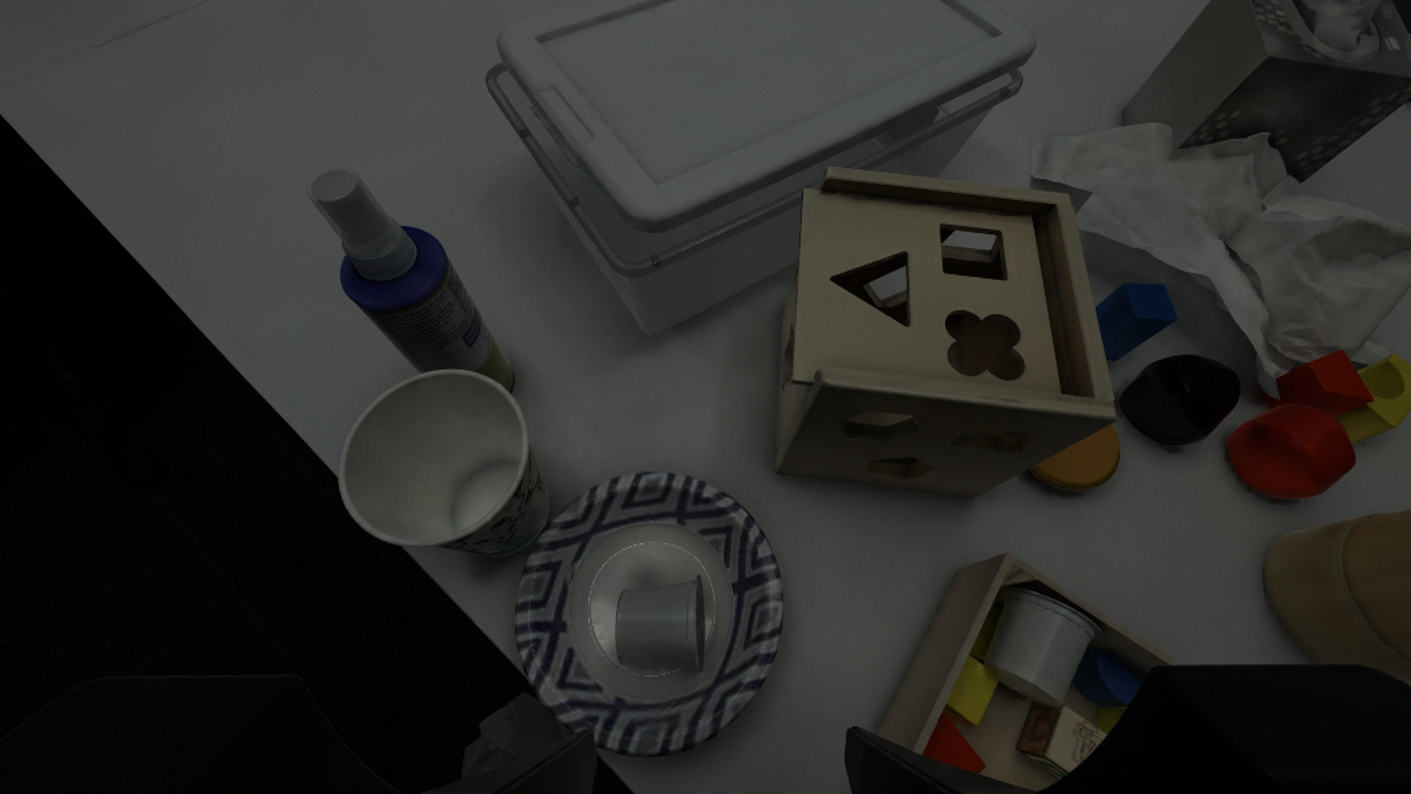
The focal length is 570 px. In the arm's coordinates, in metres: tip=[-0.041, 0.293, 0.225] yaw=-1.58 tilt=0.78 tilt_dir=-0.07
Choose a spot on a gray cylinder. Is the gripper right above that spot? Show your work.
Gray cylinder: pixel (642, 618)
Going straight down, the gripper lands at: (698, 696)
Error right in the image: about -0.030 m
Error up in the image: about 0.040 m
Image right, in the arm's axes = (cos(yaw), sin(yaw)) = (cos(-1.58), sin(-1.58)) = (-0.009, -1.000)
Image up, in the arm's axes = (-sin(yaw), cos(yaw)) = (1.000, -0.009)
Move = error right * image right + error up * image up = -0.030 * (-0.009, -1.000) + 0.040 * (1.000, -0.009) = (0.040, 0.030) m
Target = tip + move = (-0.041, 0.293) + (0.040, 0.030) = (-0.001, 0.323) m
Length of the move = sqrt(0.040^2 + 0.030^2) = 0.050 m
Lined up (within 0.02 m)? 0.050 >= 0.02, so no
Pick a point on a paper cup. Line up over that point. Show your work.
Paper cup: pixel (465, 437)
Going straight down, the gripper lands at: (698, 696)
Error right in the image: about -0.141 m
Error up in the image: about 0.143 m
Image right, in the arm's axes = (cos(yaw), sin(yaw)) = (cos(-1.58), sin(-1.58)) = (-0.009, -1.000)
Image up, in the arm's axes = (-sin(yaw), cos(yaw)) = (1.000, -0.009)
Move = error right * image right + error up * image up = -0.141 * (-0.009, -1.000) + 0.143 * (1.000, -0.009) = (0.144, 0.140) m
Target = tip + move = (-0.041, 0.293) + (0.144, 0.140) = (0.103, 0.433) m
Length of the move = sqrt(0.144^2 + 0.140^2) = 0.201 m
Lined up before the move (within 0.02 m)? 0.201 >= 0.02, so no
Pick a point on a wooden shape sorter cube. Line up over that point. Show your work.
Wooden shape sorter cube: pixel (933, 415)
Going straight down, the gripper lands at: (698, 696)
Error right in the image: about 0.114 m
Error up in the image: about 0.127 m
Image right, in the arm's axes = (cos(yaw), sin(yaw)) = (cos(-1.58), sin(-1.58)) = (-0.009, -1.000)
Image up, in the arm's axes = (-sin(yaw), cos(yaw)) = (1.000, -0.009)
Move = error right * image right + error up * image up = 0.114 * (-0.009, -1.000) + 0.127 * (1.000, -0.009) = (0.126, -0.115) m
Target = tip + move = (-0.041, 0.293) + (0.126, -0.115) = (0.085, 0.178) m
Length of the move = sqrt(0.126^2 + (-0.115)^2) = 0.171 m
Lined up before the move (within 0.02 m)? 0.171 >= 0.02, so no
